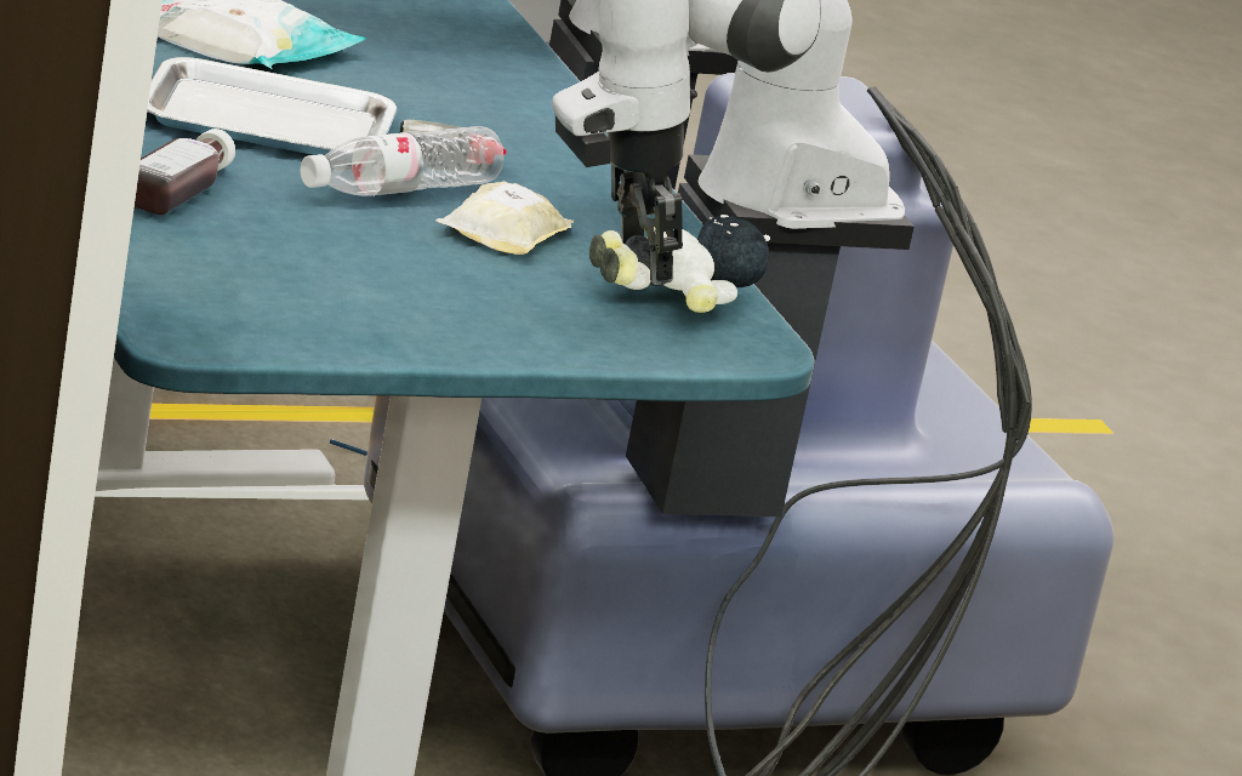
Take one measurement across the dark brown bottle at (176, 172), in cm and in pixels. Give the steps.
Physical span ≈ 6.2 cm
Endpoints: (161, 146), (191, 197)
Span in pixels = √((191 − 161)² + (197 − 146)²) = 59 px
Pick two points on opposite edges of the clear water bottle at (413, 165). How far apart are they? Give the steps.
Physical span ≈ 5.8 cm
Endpoints: (411, 133), (416, 189)
Span in pixels = √((416 − 411)² + (189 − 133)²) = 56 px
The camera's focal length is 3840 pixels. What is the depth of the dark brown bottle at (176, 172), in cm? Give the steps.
Depth = focal length × physical span / span in pixels = 3840 × 6.2 / 59 = 403.5 cm
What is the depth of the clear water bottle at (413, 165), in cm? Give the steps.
Depth = focal length × physical span / span in pixels = 3840 × 5.8 / 56 = 397.7 cm
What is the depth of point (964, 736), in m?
4.586
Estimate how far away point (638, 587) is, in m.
4.234
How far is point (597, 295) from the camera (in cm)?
384.3
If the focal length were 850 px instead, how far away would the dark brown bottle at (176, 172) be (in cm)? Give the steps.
Depth = focal length × physical span / span in pixels = 850 × 6.2 / 59 = 89.3 cm
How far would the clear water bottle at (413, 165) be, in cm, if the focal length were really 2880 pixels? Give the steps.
Depth = focal length × physical span / span in pixels = 2880 × 5.8 / 56 = 298.3 cm
